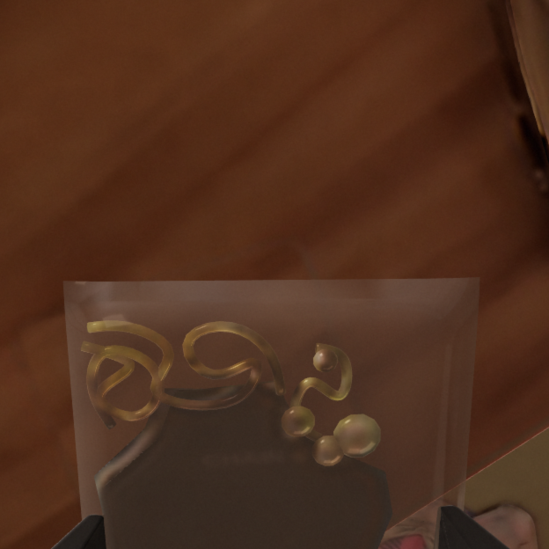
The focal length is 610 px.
point (493, 157) z-depth:
137 millimetres
point (59, 337) depth (from camera):
141 millimetres
real distance point (59, 337) to point (493, 157):
108 millimetres
